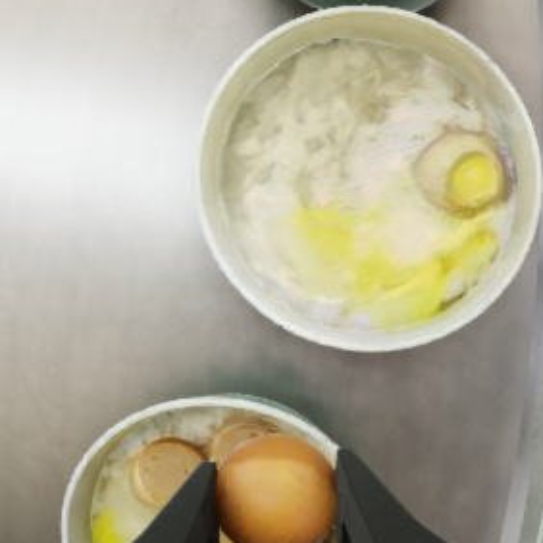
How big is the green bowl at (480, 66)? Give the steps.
Actual span ≈ 16.5 cm
Opposite edges: (243, 54), (492, 303)
Apparent span = √((492 − 243)² + (303 − 54)²) = 352 px
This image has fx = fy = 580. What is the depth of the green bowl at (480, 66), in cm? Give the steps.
Distance from the camera = focal length × actual span / apparent span = 580 × 16.5 / 352 = 27.2 cm
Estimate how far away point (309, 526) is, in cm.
9.8
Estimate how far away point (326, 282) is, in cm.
26.8
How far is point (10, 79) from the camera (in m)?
0.33
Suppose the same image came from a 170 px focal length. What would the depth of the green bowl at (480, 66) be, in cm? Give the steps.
Distance from the camera = focal length × actual span / apparent span = 170 × 16.5 / 352 = 8.0 cm
